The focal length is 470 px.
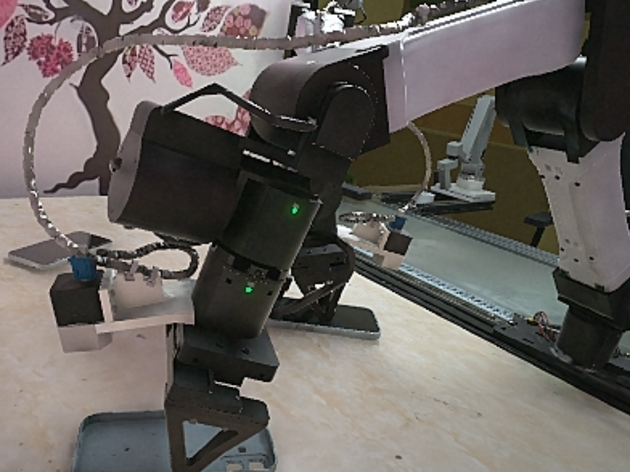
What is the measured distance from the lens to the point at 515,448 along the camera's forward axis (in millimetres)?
445

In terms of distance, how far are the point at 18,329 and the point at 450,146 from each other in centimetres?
123.2

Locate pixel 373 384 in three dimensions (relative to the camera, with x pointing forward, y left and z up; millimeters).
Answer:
(499, -60, -159)

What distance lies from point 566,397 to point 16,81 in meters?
1.040

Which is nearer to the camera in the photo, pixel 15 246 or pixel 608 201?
pixel 608 201

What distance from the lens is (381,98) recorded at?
11.54 inches

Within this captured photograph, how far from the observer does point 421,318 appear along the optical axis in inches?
26.88

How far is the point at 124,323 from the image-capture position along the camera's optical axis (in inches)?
11.39

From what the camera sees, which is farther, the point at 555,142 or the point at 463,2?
the point at 555,142

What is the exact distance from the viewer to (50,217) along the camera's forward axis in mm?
800

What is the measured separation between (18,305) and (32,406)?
0.617 feet

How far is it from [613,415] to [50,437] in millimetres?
565

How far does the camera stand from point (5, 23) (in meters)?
0.835

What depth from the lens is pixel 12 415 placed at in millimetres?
353

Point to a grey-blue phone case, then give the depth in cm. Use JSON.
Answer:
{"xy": [347, 334], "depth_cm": 58.2}

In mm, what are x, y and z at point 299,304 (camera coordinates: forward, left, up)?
(336, 12, -50)

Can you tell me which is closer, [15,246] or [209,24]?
[15,246]

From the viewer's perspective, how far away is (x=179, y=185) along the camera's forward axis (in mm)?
248
